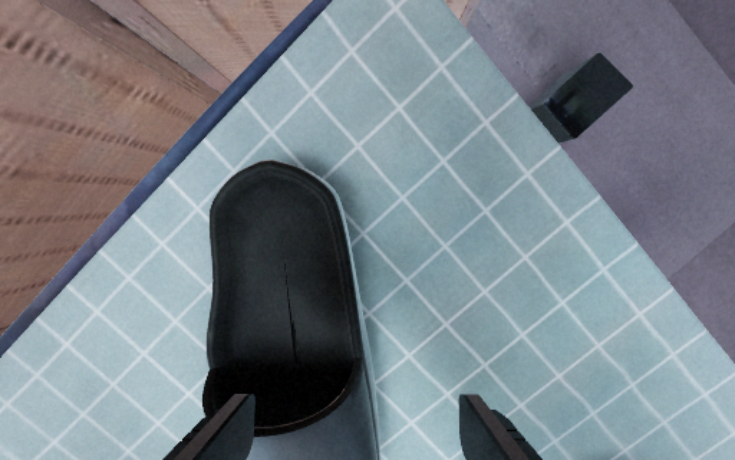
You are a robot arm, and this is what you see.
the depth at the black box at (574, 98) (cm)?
approximately 73.4 cm

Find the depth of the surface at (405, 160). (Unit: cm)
approximately 17.3 cm

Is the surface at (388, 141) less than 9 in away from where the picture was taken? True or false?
true

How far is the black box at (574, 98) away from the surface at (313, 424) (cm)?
approximately 101.9 cm

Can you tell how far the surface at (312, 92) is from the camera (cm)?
approximately 16.7 cm

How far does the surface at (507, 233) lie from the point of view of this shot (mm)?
approximately 180 mm

